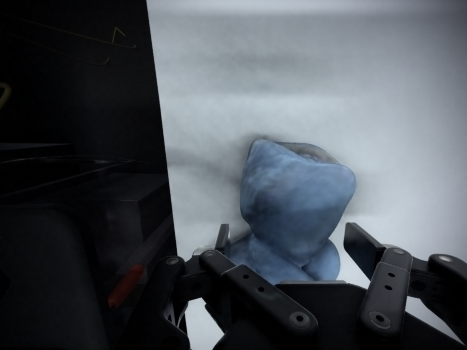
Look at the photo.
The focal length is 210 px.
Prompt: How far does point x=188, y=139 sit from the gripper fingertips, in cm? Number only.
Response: 10.5

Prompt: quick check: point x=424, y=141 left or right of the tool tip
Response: right

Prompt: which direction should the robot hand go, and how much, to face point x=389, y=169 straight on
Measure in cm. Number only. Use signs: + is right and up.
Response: 8.5, 4.4

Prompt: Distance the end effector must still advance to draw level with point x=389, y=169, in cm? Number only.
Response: 1.7

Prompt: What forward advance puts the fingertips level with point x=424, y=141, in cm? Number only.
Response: 1.6

